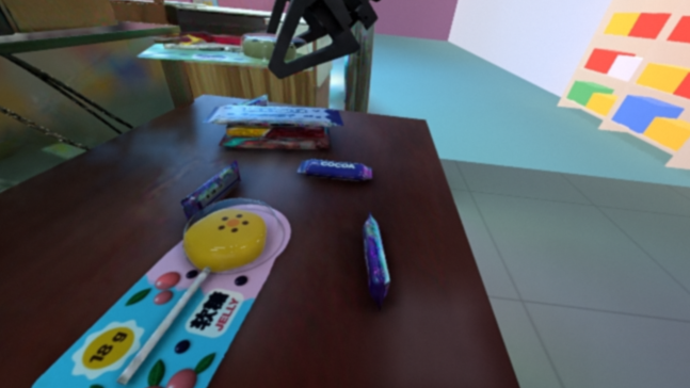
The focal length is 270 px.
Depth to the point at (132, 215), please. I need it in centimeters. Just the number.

22.6

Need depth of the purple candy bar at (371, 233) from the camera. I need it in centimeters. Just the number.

19.2

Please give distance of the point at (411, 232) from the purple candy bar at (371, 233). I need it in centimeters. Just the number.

5.3

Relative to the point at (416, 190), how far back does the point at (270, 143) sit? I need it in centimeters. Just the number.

4.8

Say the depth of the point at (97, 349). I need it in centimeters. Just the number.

14.0

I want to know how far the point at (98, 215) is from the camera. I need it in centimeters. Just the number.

22.4

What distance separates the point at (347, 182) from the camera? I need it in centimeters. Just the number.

28.8

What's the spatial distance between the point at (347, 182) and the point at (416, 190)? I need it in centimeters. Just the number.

7.5

